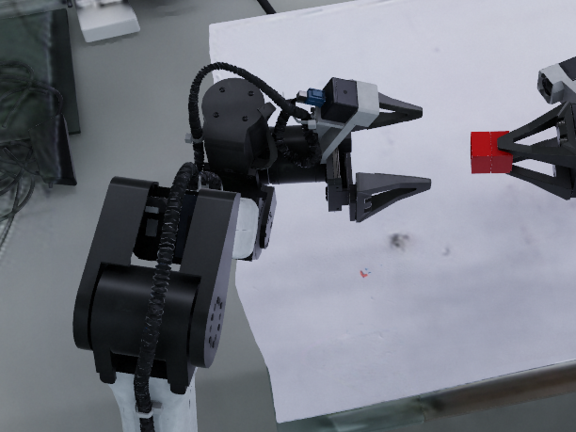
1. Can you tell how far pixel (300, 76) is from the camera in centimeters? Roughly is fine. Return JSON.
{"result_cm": 119}
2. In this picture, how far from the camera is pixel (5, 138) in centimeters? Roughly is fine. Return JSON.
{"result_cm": 184}
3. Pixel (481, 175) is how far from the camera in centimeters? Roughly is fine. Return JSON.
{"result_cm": 112}
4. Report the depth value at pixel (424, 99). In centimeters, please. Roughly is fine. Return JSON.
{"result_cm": 117}
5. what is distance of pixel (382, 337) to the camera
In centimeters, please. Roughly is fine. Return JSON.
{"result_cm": 105}
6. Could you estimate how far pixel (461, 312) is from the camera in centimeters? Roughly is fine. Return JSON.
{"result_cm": 105}
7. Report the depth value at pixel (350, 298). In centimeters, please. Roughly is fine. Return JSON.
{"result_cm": 107}
